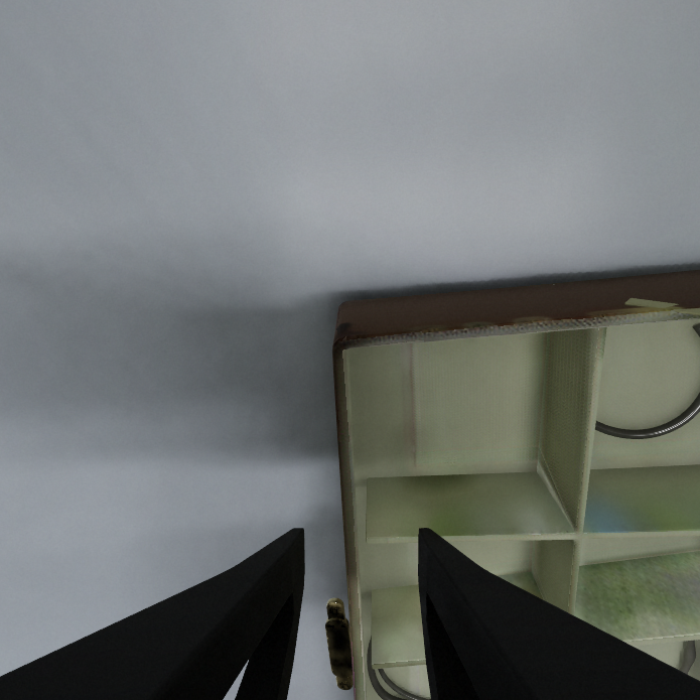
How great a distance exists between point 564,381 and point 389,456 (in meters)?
0.081

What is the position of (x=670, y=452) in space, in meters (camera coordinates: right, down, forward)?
(0.143, 0.043, 0.189)

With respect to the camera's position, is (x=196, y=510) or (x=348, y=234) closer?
(x=348, y=234)

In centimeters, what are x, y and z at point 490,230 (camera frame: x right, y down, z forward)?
(5.7, -5.0, 16.3)

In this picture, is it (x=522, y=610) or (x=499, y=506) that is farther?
(x=499, y=506)

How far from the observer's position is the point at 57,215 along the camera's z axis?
16.9 cm

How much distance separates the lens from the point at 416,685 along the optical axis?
0.239 meters

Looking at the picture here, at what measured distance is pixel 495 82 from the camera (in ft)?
0.471

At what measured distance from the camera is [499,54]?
0.140 meters

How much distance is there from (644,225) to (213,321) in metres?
0.182

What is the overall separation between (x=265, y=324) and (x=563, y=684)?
154mm

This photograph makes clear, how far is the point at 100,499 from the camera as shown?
0.214 m

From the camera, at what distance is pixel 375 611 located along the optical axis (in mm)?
209

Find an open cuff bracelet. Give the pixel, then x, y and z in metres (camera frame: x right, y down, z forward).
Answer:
(647, 434), at (0.129, 0.034, 0.182)

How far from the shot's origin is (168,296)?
17.9cm

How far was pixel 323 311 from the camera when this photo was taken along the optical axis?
178 millimetres

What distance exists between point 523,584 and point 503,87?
21.6 centimetres

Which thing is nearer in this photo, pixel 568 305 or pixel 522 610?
pixel 522 610
